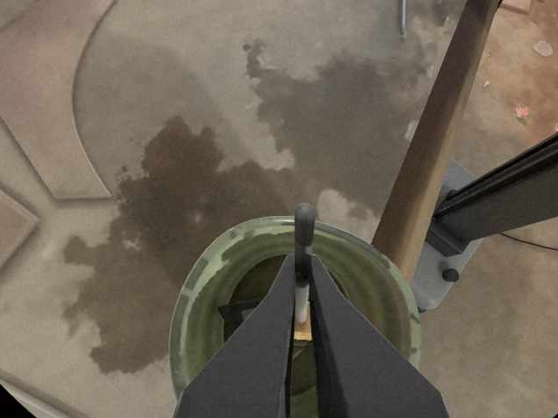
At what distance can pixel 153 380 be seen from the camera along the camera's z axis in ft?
1.106

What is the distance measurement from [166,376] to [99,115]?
327 mm

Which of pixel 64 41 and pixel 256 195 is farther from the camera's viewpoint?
pixel 64 41

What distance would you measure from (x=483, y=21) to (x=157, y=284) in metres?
0.657

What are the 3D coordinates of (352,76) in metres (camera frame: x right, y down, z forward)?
(0.105, -0.188, 0.441)

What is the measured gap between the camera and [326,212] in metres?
0.387

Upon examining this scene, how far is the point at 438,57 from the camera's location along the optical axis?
0.452 m

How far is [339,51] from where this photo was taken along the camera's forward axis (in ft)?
1.482

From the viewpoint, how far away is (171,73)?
1.435ft

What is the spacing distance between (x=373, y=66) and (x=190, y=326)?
41.3 cm

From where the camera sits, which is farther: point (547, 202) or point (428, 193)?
point (547, 202)

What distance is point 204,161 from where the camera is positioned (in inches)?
15.89

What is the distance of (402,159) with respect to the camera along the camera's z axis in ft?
1.338

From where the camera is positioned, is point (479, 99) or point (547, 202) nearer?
point (547, 202)

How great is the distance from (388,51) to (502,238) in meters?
1.062

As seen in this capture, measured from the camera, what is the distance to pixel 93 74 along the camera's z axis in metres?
0.435

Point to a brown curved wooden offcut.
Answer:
[10, 60]

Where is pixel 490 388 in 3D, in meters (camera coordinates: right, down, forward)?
(0.717, 0.610, 1.034)
